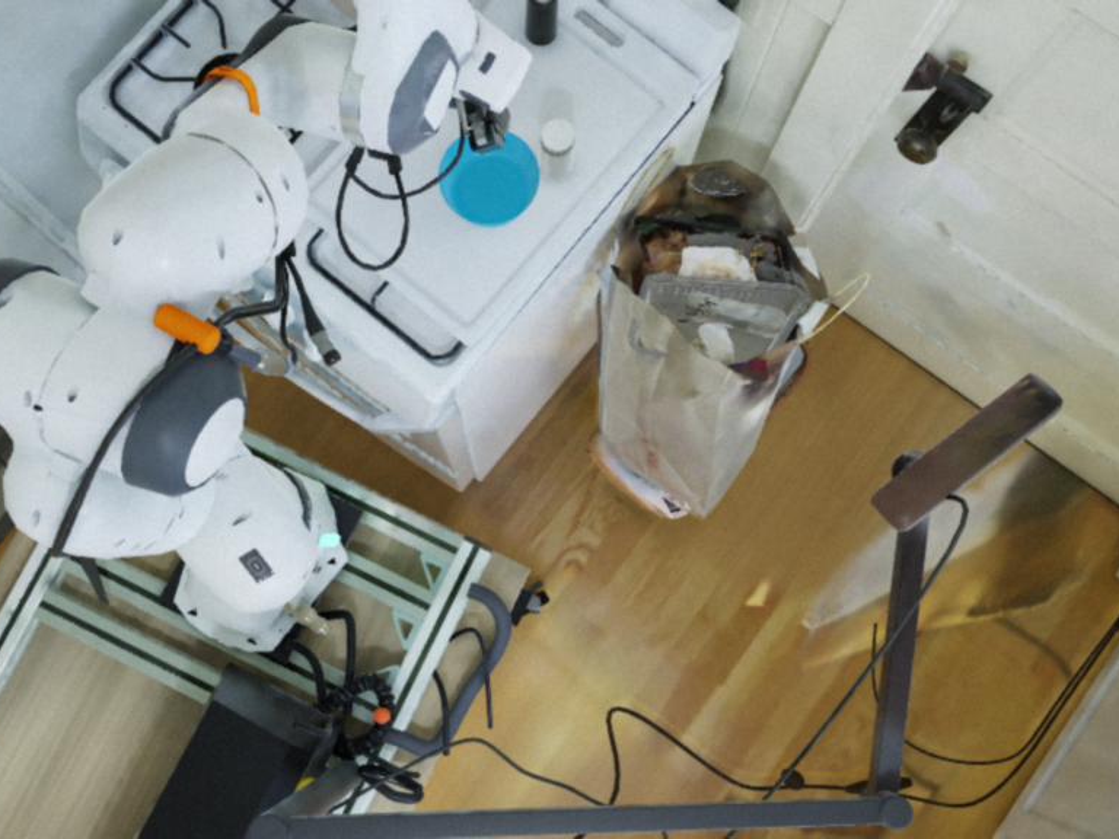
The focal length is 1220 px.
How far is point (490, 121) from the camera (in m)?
1.295
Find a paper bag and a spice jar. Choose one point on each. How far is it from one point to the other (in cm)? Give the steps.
Paper bag: at (717, 407), depth ≈ 157.5 cm
Spice jar: at (557, 165), depth ≈ 144.2 cm
Gap across the image ≈ 35.3 cm
Depth gap = 157.5 - 144.2 = 13.3 cm
Total distance = sqrt(gap across the image^2 + depth gap^2) = sqrt(35.3^2 + 13.3^2) = 37.7 cm
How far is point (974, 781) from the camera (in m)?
2.303
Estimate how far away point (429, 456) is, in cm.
205.1
